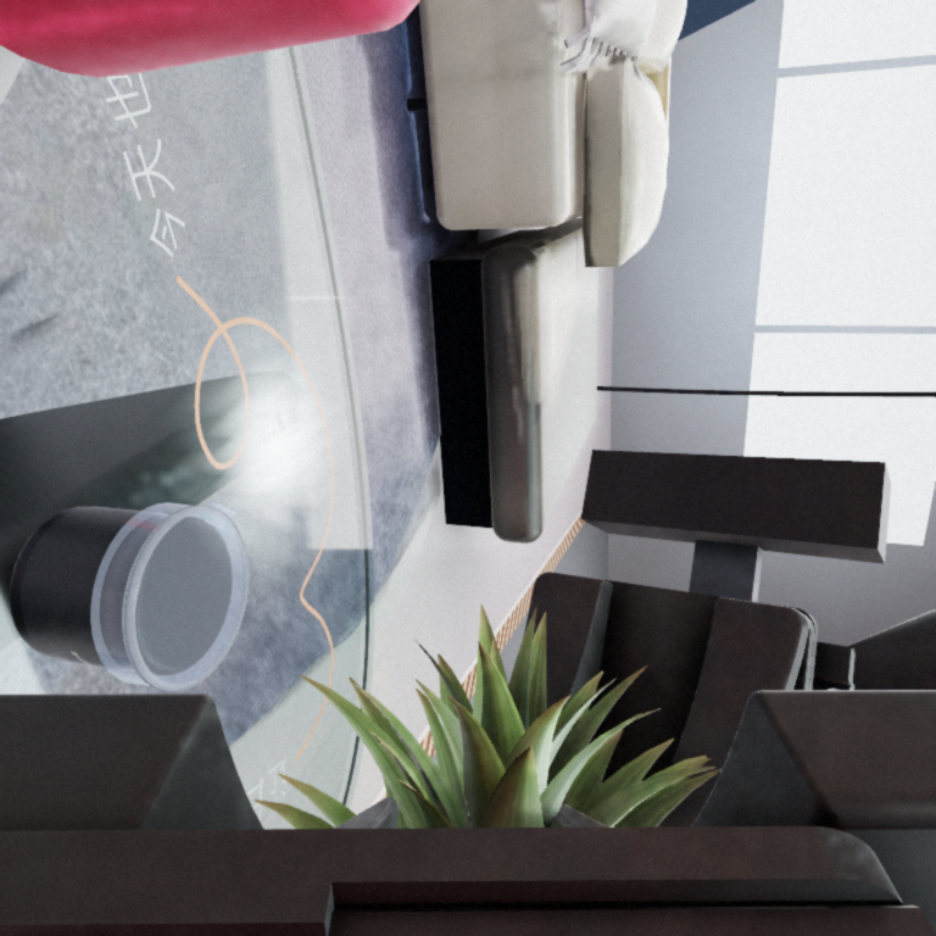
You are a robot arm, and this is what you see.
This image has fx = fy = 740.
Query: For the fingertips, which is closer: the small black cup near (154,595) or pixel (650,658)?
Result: Pixel (650,658).
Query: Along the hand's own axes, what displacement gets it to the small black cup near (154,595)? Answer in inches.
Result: Left 4.3 in, then down 0.8 in, then forward 4.3 in.
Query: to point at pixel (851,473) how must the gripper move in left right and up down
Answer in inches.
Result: Right 4.4 in, then up 1.4 in.
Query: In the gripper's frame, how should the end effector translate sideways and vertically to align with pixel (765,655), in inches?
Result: Right 2.8 in, then up 0.6 in.
